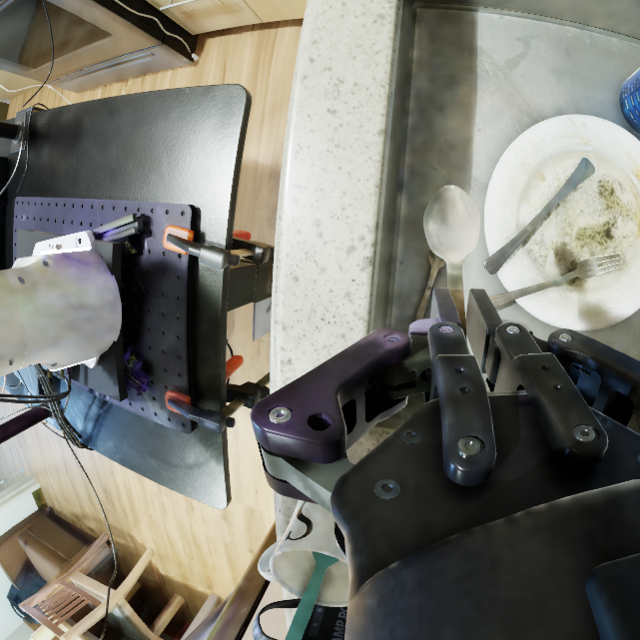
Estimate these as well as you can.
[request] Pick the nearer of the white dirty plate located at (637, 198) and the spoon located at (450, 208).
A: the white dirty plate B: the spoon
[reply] B
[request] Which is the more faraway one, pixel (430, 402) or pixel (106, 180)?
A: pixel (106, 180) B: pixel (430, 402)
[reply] A
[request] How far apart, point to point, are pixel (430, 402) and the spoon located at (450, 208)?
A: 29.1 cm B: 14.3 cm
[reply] B
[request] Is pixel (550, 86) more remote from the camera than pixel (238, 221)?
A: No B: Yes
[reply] A
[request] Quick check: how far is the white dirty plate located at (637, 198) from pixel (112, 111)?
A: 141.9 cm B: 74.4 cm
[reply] B
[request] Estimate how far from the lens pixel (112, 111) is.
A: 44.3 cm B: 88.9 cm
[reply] A
